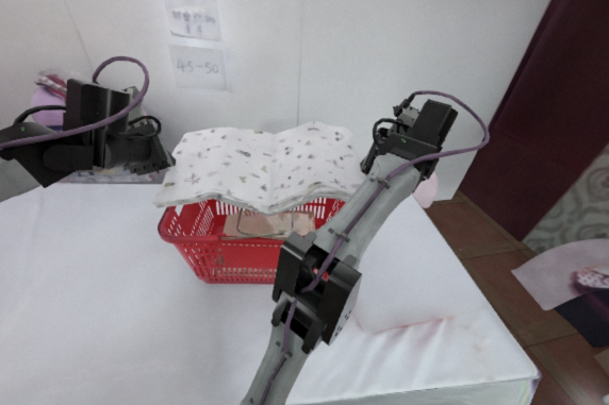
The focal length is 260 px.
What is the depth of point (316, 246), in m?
0.290
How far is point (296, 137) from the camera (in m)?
0.707
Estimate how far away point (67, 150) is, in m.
0.345
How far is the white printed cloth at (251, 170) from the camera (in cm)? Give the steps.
Real size ≈ 44.1 cm
Endpoints: (165, 176), (359, 164)
Size in pixels = sqrt((359 - 165)^2 + (176 - 164)^2) = 194 px
Distance from the camera = focal length * real size / size in pixels = 260 * 44.1 / 194 = 59.1 cm
